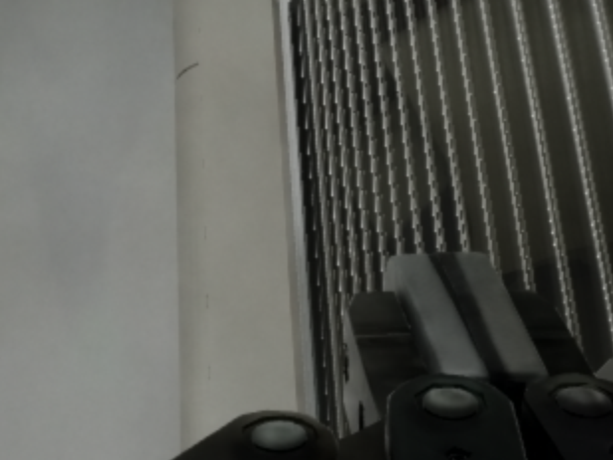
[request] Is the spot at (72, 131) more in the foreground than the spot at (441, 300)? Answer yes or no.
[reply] no
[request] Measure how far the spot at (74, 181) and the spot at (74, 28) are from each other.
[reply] 134 mm
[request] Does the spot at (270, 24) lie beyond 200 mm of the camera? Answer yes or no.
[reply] yes
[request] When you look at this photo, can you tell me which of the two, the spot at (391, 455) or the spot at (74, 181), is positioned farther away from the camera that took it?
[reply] the spot at (74, 181)
